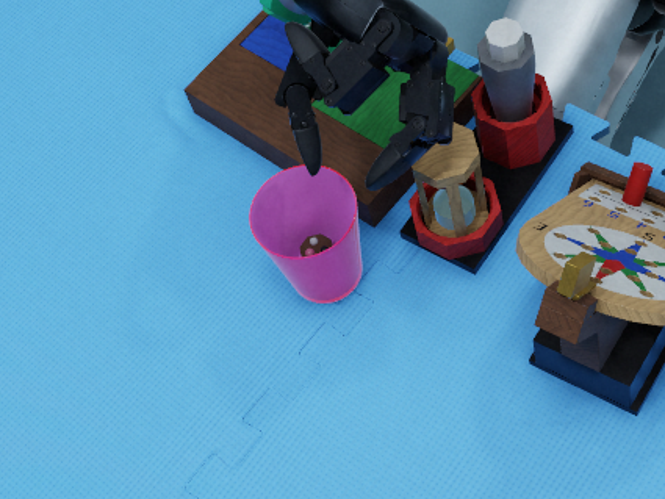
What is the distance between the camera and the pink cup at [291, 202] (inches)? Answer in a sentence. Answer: Its depth is about 36.6 inches.
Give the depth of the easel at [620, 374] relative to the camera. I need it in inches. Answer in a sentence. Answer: I'd estimate 33.1 inches.
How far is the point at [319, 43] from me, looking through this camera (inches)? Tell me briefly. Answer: Around 30.6 inches.
